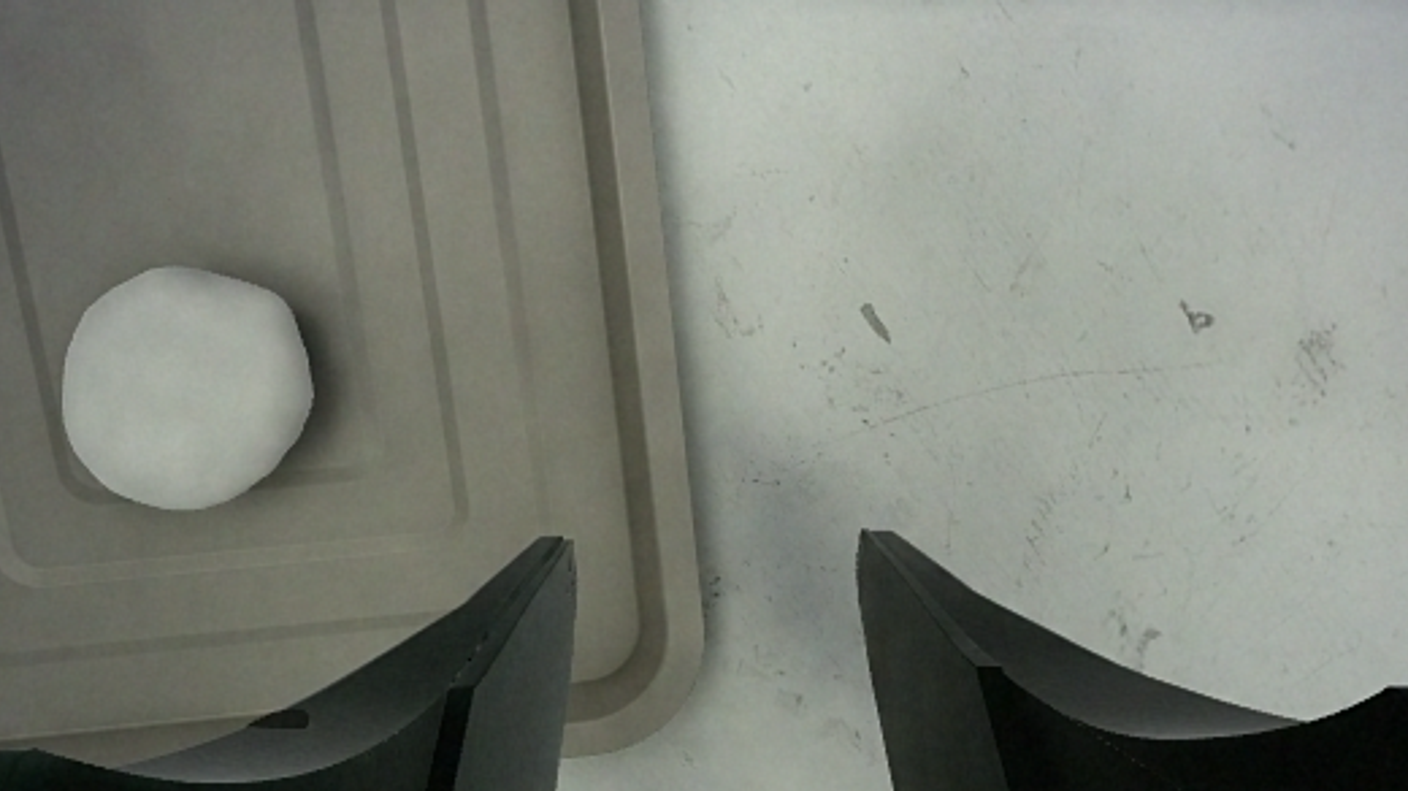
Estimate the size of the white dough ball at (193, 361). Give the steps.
Actual size ~ 6.1 cm
Edge pixels: (154, 506), (217, 273)
Size in the image = sqrt((217 - 154)**2 + (506 - 273)**2) = 241 px
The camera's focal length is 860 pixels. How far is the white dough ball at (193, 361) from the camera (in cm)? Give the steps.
Distance = focal length * actual size / size in the image = 860 * 6.1 / 241 = 21.8 cm
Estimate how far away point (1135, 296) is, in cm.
24.6
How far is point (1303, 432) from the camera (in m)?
0.254
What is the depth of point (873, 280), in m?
0.242
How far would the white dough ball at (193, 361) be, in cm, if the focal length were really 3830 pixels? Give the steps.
Distance = focal length * actual size / size in the image = 3830 * 6.1 / 241 = 96.9 cm
